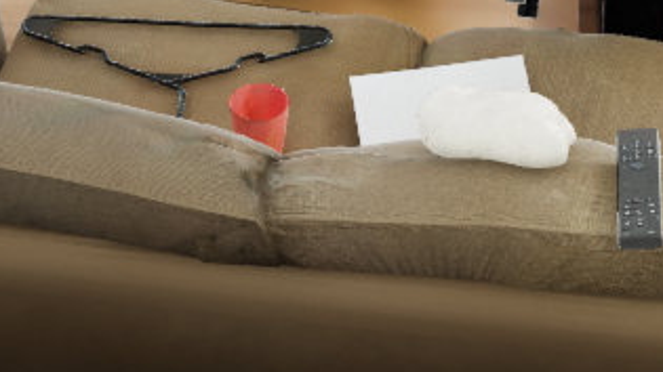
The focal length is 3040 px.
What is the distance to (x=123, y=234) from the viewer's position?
325.2 cm

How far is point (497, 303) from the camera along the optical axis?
125.23 inches

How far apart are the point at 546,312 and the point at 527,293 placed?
1.13 inches

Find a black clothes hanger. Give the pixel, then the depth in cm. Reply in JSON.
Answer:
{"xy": [316, 32], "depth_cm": 405.2}

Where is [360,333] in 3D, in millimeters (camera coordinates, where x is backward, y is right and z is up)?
(-3226, 31, -156)

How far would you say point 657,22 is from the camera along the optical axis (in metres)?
4.06

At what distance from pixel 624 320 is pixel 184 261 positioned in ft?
1.55

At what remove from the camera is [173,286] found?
10.651 feet

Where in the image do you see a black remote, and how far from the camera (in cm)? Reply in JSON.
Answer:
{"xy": [645, 192], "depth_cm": 312.2}

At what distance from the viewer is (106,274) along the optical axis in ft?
10.69

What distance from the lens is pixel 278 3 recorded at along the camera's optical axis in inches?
197.43

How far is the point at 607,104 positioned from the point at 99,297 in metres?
0.91

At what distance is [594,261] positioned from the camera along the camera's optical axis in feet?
10.30

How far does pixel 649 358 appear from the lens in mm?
3164

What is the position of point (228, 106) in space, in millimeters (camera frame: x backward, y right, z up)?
(-3944, -134, 104)

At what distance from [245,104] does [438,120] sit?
695mm
